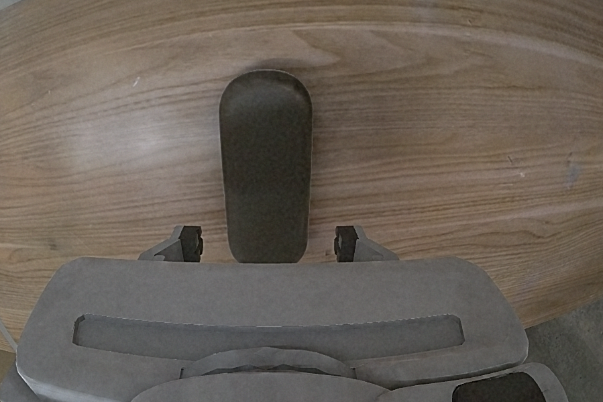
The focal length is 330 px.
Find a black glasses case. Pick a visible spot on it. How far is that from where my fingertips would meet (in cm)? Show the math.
Where the fingertips would meet: pixel (268, 235), depth ~ 19.3 cm
Black glasses case: pixel (276, 228), depth ~ 24.5 cm
Ahead = object depth - fingertip depth = 24.5 - 19.3 = 5.2 cm
Right of the fingertips ~ 0.6 cm
Down from the fingertips ~ 0.1 cm
Distance = sqrt(ahead**2 + right**2 + down**2) = sqrt(5.2**2 + 0.6**2 + 0.1**2) = 5.2 cm
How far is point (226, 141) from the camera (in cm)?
21.7
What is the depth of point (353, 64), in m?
0.225
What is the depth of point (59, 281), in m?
0.122
